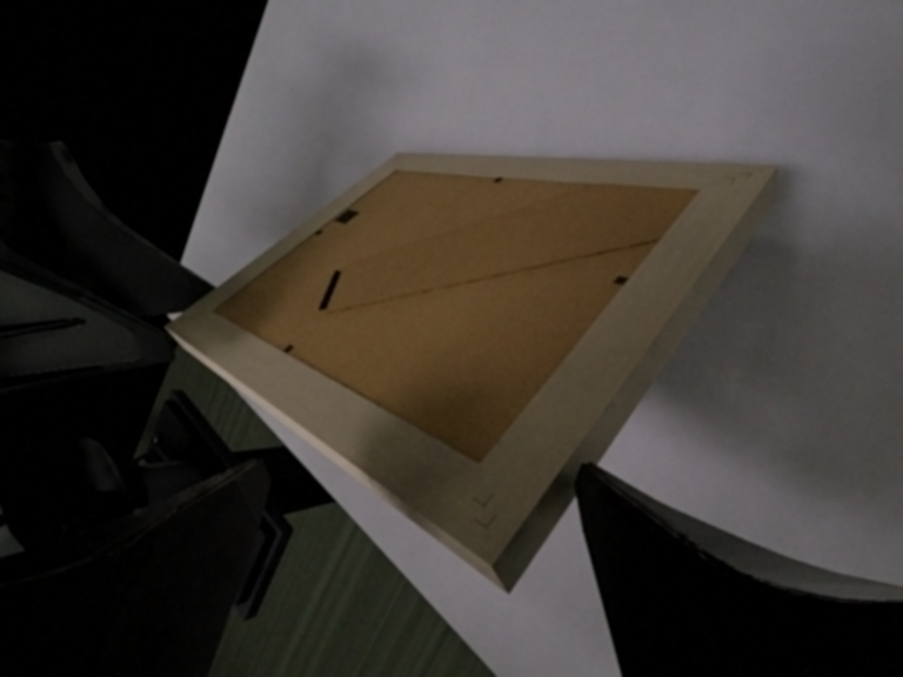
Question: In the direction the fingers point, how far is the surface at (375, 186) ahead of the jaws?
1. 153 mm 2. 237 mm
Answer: 2

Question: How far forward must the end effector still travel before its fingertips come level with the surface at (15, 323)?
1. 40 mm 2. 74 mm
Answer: 2

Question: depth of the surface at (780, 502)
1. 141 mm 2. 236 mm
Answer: 2

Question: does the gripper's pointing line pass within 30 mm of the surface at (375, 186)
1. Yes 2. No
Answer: 2

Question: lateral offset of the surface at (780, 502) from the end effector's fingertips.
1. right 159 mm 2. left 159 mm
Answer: 1

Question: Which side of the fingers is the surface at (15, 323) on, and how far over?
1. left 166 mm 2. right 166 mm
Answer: 1

